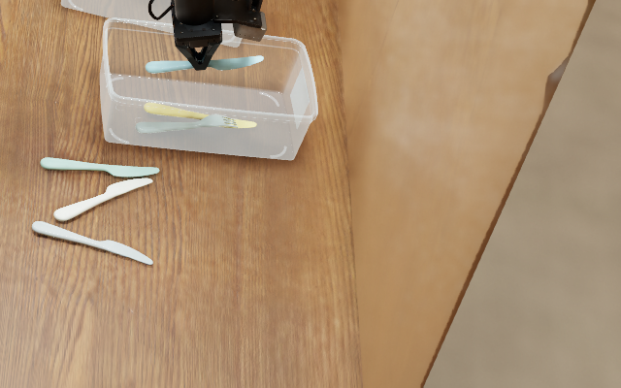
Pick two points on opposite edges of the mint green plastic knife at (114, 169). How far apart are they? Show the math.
True size ≈ 16.6 cm
Opposite edges: (40, 162), (155, 173)
Apparent size = sqrt((155 - 40)^2 + (173 - 162)^2) = 116 px
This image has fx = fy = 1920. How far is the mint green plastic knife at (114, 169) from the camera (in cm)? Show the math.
Distance from the camera = focal length * true size / apparent size = 1920 * 16.6 / 116 = 274.8 cm
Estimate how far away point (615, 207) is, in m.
4.20
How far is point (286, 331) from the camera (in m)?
2.61
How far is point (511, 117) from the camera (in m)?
2.10
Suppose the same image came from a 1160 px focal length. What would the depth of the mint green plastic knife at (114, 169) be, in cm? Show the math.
Distance from the camera = focal length * true size / apparent size = 1160 * 16.6 / 116 = 166.0 cm
